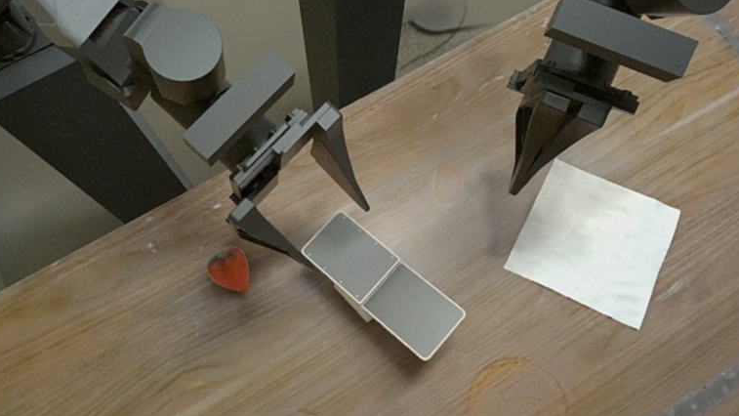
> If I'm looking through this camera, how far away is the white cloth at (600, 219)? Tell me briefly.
0.700 m, roughly.
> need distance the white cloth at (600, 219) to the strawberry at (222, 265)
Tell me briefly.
Just about 0.415 m.
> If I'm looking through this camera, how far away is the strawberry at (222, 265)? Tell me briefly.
I'd estimate 0.632 m.
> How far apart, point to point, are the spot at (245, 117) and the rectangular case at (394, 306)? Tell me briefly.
Somewhere around 0.257 m.
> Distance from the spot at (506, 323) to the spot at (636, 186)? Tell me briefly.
~0.220 m
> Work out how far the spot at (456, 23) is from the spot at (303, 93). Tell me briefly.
I get 0.487 m.
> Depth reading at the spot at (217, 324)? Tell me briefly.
Roughly 0.655 m.
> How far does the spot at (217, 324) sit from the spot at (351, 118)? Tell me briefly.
Straight line: 0.282 m.
